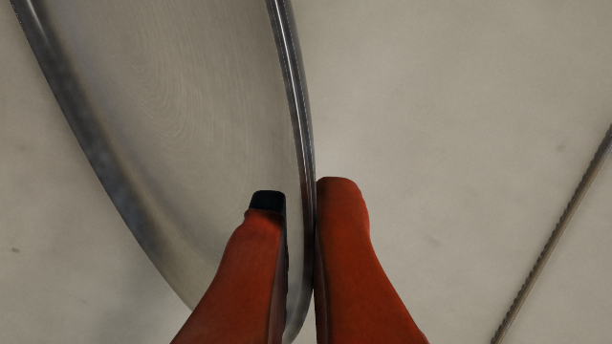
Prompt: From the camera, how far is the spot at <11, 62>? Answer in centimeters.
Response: 28.9

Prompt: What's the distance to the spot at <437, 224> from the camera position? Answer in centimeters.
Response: 33.7

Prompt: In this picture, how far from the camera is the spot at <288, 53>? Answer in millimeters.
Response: 77

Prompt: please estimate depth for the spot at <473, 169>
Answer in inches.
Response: 13.0

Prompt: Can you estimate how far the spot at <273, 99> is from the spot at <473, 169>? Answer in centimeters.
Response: 24.3

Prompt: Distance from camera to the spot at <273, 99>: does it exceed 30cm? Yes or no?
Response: no

